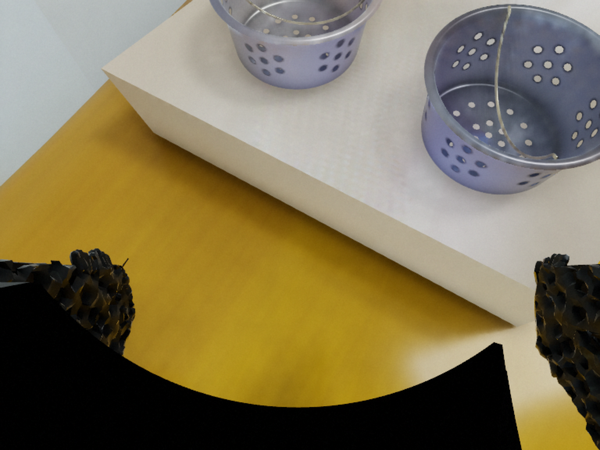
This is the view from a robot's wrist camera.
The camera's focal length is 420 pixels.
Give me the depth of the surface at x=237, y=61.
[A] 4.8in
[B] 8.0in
[B] 8.0in
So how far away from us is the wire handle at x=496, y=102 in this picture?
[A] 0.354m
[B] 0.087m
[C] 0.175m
[C] 0.175m
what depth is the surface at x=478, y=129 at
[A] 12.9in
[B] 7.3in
[B] 7.3in
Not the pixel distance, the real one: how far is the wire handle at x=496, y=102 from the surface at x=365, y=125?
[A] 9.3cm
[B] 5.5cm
[B] 5.5cm
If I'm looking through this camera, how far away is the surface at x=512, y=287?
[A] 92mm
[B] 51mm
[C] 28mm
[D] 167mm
[D] 167mm
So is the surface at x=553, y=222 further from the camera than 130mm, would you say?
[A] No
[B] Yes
[B] Yes
